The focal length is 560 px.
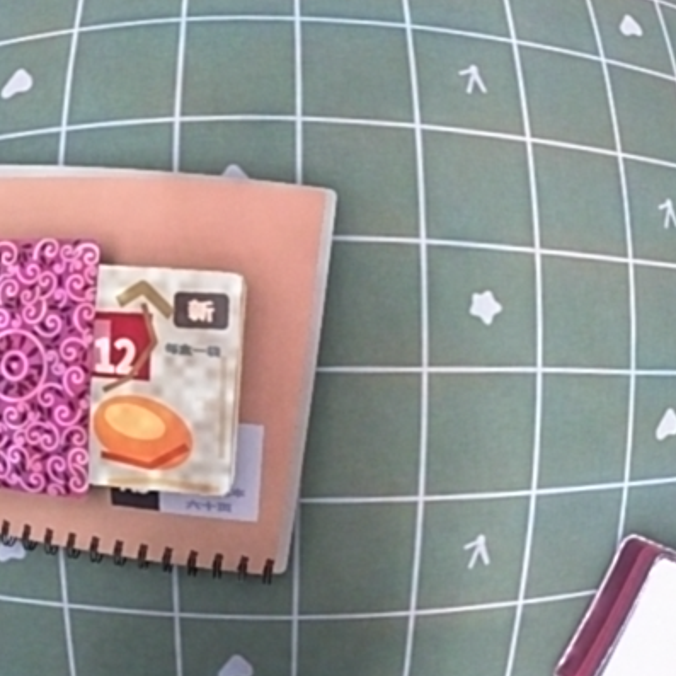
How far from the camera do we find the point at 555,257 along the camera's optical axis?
0.227m

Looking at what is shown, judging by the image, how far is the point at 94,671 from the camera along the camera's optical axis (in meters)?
0.197

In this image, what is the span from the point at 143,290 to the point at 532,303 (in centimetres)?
15.1

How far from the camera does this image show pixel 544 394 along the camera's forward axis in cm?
22.4

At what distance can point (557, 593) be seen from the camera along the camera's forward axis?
0.731 feet

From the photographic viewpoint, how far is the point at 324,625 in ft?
0.688

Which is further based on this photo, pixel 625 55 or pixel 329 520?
pixel 625 55

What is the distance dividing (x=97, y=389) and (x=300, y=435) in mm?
74

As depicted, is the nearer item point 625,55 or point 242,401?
point 242,401

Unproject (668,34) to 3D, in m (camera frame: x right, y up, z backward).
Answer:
(0.184, 0.164, -0.242)

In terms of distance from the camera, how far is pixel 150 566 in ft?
0.662

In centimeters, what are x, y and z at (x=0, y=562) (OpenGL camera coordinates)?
(-14.0, -9.5, -19.3)

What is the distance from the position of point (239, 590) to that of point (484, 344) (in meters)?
0.138

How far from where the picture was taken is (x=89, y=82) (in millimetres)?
205

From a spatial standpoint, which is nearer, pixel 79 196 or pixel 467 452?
pixel 79 196

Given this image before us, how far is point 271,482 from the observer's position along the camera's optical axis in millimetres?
200

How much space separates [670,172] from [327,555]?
0.237 m
